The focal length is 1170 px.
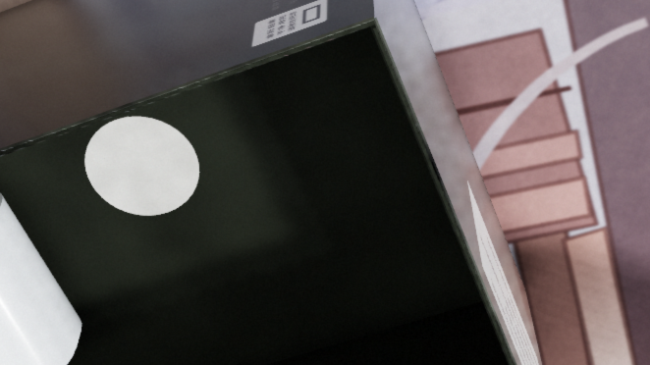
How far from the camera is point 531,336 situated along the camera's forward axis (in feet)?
0.89

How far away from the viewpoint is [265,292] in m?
0.30

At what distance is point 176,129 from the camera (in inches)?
10.65

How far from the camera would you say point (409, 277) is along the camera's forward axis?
0.960 ft

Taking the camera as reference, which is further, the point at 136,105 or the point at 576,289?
the point at 576,289

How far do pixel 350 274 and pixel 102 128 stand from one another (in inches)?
2.80

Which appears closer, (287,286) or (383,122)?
(383,122)

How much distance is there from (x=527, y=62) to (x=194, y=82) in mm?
103

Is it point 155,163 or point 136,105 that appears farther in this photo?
point 155,163

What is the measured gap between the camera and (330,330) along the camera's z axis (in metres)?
0.30

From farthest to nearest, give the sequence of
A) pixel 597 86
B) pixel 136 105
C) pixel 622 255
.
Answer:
1. pixel 622 255
2. pixel 597 86
3. pixel 136 105

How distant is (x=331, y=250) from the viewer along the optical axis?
28.9 cm

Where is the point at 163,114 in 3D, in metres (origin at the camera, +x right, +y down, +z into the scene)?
(-0.037, -0.016, 0.269)

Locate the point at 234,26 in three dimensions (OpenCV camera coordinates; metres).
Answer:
(-0.015, -0.026, 0.197)

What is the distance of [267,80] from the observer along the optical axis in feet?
0.86

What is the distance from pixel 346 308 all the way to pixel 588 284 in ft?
0.20

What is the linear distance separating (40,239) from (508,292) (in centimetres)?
11.6

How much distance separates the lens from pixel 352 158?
0.900 ft

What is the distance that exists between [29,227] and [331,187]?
2.93 inches

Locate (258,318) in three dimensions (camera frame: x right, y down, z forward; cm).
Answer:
(-1.7, 3.5, 30.0)

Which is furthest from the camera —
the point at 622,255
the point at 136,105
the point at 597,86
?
the point at 622,255

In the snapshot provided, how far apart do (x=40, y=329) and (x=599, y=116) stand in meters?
0.14

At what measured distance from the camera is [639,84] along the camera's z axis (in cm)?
26.6
